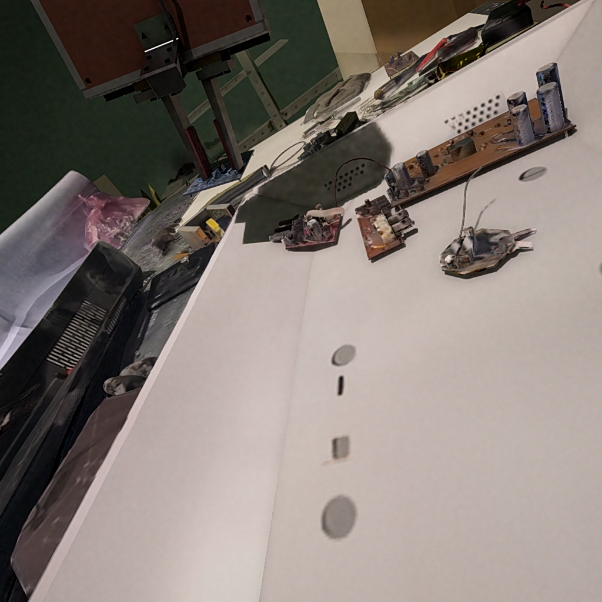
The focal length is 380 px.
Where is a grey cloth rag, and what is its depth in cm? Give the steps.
Pixel: (352, 83)
Edges: (305, 116), (371, 74)
Span in pixels = √((371 − 305)² + (116 − 74)²) = 78 px
Real span ≈ 18.2 cm
Distance = focal length × real span ÷ span in pixels = 380 × 18.2 ÷ 78 = 88.7 cm
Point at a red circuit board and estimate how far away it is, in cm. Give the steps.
Pixel: (325, 226)
Edges: (274, 230), (339, 222)
Span in pixels = √((339 − 274)² + (230 − 222)²) = 65 px
Real span ≈ 6.8 cm
Distance = focal length × real span ÷ span in pixels = 380 × 6.8 ÷ 65 = 39.8 cm
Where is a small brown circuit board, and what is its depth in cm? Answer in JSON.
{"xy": [381, 222], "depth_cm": 30.9}
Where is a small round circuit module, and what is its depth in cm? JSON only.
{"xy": [474, 244], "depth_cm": 24.0}
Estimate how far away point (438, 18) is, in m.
1.276
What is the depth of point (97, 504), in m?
0.195
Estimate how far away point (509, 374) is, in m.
0.176
